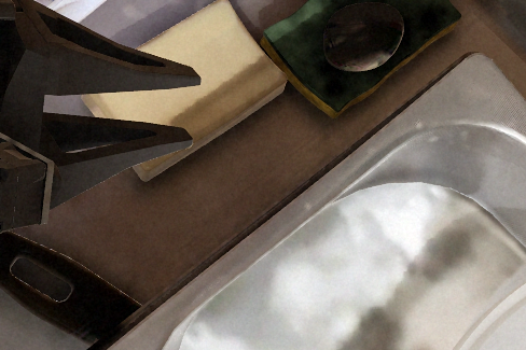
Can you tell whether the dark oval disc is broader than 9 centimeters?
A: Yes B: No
B
